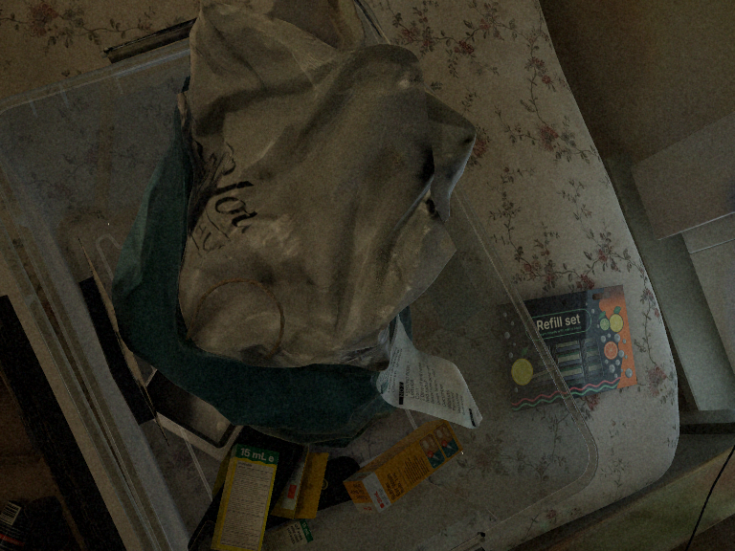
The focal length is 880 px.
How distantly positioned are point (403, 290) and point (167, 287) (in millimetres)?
212

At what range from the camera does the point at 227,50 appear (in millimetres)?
694

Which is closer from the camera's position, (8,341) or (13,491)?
(8,341)

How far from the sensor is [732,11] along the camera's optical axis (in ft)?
4.05

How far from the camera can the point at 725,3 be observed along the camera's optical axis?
4.077ft

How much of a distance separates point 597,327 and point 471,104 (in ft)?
1.08

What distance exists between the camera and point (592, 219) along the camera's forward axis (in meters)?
1.17

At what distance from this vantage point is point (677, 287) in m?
1.51

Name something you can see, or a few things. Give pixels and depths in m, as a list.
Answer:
- orange carton (426,456): 0.986 m
- paper receipt (424,383): 0.854 m

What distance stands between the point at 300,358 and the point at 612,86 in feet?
3.38

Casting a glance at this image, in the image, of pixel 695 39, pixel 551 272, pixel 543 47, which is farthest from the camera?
pixel 695 39

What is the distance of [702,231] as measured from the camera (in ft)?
4.85

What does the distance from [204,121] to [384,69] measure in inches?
6.66

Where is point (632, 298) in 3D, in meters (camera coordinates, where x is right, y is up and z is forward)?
(0.355, -0.031, 1.178)

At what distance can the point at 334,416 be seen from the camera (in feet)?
2.57

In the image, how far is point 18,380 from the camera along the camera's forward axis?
2.872 feet

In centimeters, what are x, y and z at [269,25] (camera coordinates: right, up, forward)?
(-7.4, 19.0, 66.5)

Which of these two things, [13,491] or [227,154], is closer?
[227,154]
